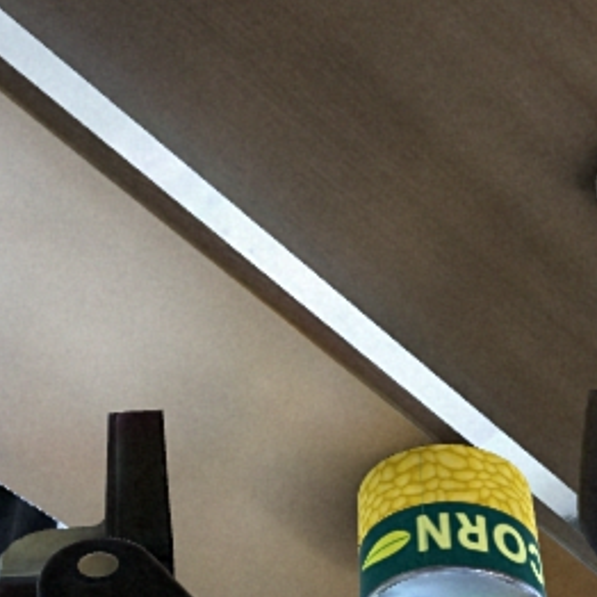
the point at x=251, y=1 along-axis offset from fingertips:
332 millimeters
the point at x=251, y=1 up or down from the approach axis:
up
